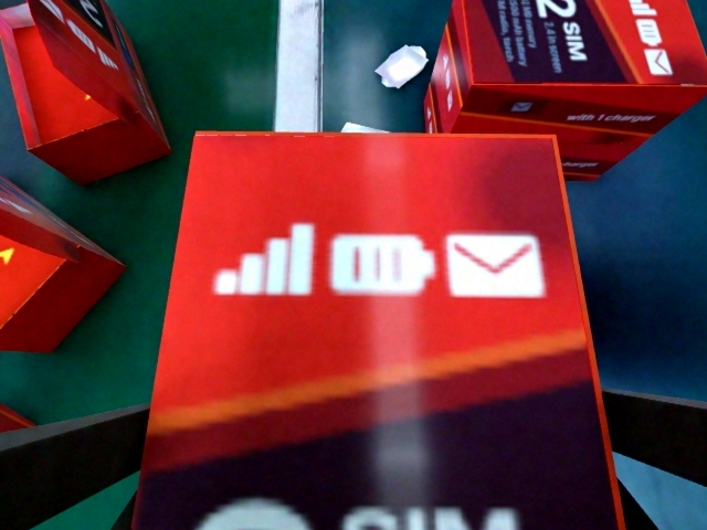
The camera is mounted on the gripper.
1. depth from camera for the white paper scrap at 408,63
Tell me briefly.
327 mm or so.
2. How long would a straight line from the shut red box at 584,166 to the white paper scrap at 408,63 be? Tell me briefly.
Around 180 mm, point to point.
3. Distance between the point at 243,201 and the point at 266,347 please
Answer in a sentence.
They're about 30 mm apart.
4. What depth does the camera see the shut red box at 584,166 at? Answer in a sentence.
I'd say 276 mm.
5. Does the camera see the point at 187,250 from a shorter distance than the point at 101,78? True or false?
True.
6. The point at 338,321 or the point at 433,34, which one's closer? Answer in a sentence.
The point at 338,321 is closest.
